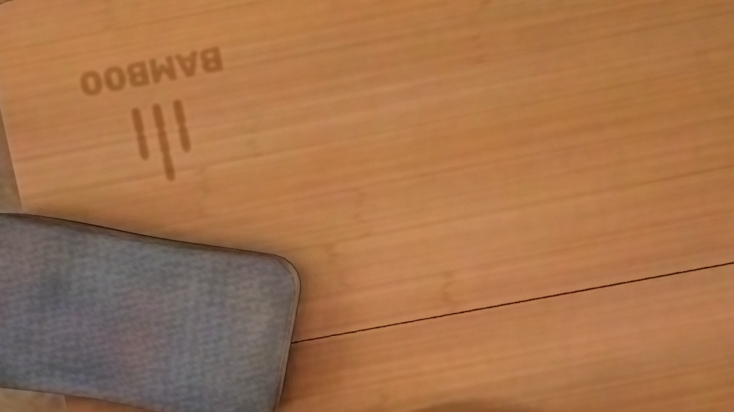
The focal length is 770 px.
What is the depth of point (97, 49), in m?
0.286
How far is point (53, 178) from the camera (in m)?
0.290
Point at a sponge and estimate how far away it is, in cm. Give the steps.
Pixel: (14, 292)
Endpoints: (107, 401), (135, 233)
Span in pixels = sqrt((135 - 107)^2 + (401 - 233)^2) = 170 px
Actual span ≈ 5.9 cm
Depth = focal length * actual span / span in pixels = 770 * 5.9 / 170 = 26.7 cm
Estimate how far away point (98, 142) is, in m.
0.289
